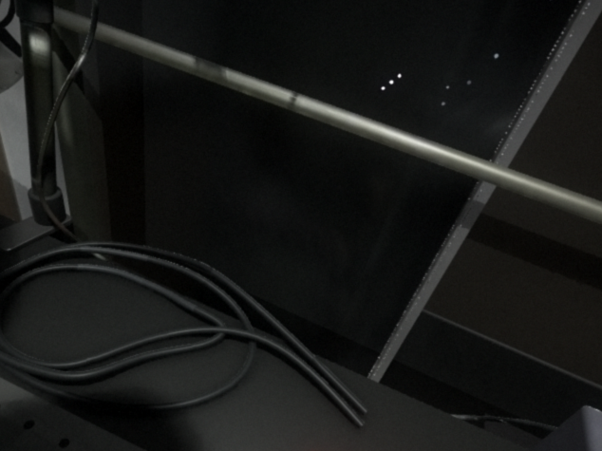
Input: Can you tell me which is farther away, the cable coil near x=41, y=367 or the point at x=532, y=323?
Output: the point at x=532, y=323
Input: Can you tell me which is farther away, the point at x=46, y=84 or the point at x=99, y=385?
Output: the point at x=46, y=84
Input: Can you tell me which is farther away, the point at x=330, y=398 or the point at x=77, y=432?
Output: the point at x=330, y=398
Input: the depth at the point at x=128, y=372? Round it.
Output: 0.29 m
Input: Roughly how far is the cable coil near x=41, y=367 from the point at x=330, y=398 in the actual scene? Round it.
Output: 0.20 m
